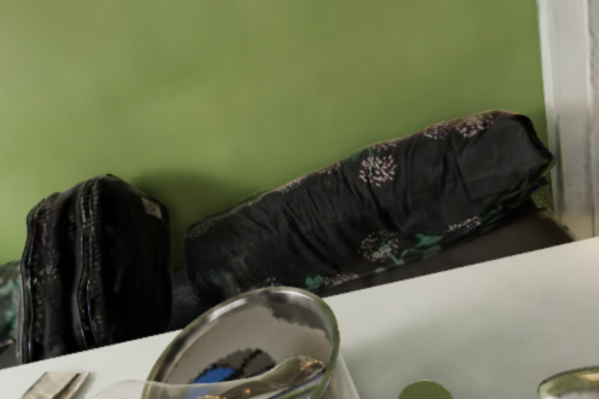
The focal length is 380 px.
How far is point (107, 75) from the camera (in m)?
0.989
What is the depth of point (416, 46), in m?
0.826
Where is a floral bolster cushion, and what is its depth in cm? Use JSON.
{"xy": [261, 247], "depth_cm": 89.6}
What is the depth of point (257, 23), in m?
0.862
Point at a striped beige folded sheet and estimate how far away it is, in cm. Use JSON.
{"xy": [51, 383], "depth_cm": 57.0}
